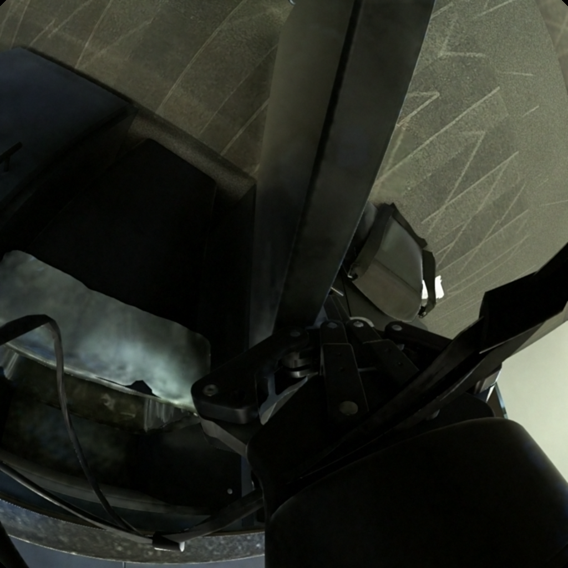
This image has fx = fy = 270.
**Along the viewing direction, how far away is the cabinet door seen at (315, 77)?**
77 mm

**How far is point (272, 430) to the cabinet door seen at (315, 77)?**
116 mm

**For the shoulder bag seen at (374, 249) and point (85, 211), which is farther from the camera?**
the shoulder bag seen at (374, 249)

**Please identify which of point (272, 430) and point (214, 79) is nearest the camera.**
point (272, 430)

